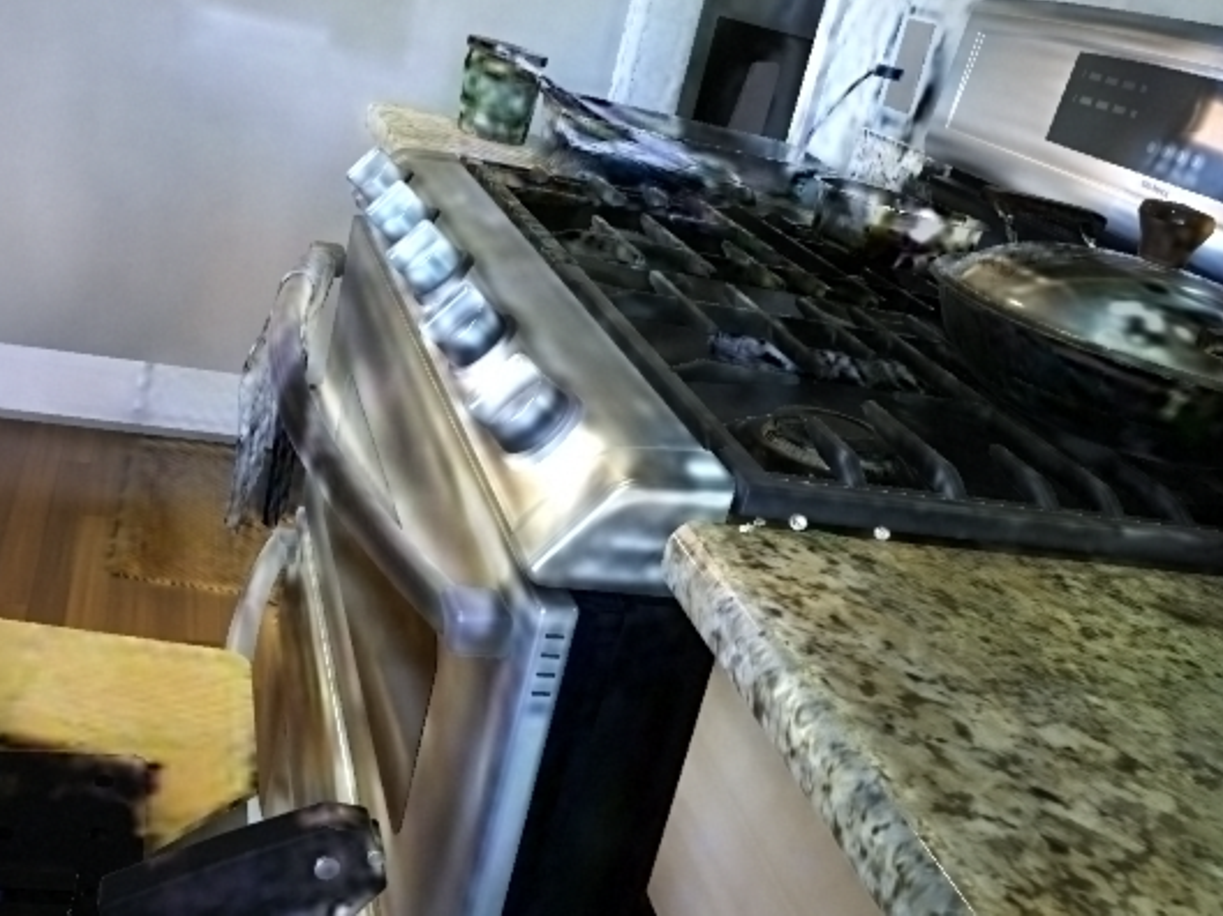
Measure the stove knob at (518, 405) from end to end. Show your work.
Real size ≈ 4.0 cm
Edge pixels: (490, 377), (547, 434)
Size in the image = sqrt((547 - 490)^2 + (434 - 377)^2) = 81 px
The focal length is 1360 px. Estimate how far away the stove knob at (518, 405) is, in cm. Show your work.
Depth = focal length * real size / size in the image = 1360 * 4.0 / 81 = 67.2 cm
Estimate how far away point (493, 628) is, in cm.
62.7
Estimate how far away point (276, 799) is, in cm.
125.3
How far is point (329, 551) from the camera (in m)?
1.158
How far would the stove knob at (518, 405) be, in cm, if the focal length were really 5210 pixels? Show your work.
Depth = focal length * real size / size in the image = 5210 * 4.0 / 81 = 257.3 cm
